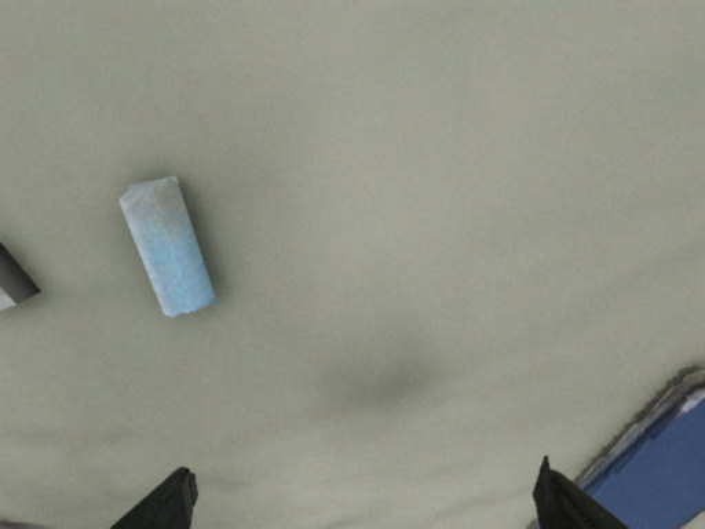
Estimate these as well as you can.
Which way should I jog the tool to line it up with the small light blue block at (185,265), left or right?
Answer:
left
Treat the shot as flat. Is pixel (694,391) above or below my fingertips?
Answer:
above
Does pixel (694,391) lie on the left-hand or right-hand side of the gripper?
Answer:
right
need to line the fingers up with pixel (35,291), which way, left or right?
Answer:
left
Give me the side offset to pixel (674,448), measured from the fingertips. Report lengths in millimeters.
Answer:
143 millimetres right
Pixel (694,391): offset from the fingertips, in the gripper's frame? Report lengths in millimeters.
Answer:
140 millimetres right, 13 millimetres down, 53 millimetres forward
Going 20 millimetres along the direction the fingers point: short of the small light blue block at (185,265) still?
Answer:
yes
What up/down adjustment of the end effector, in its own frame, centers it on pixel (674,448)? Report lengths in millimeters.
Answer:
47 millimetres down
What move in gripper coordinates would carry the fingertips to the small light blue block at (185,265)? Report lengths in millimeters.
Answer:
62 millimetres left, 47 millimetres up, 42 millimetres forward
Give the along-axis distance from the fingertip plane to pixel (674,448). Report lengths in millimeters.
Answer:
approx. 54 millimetres
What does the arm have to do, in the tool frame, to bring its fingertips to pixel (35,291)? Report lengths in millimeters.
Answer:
129 millimetres left, 31 millimetres up, 53 millimetres forward
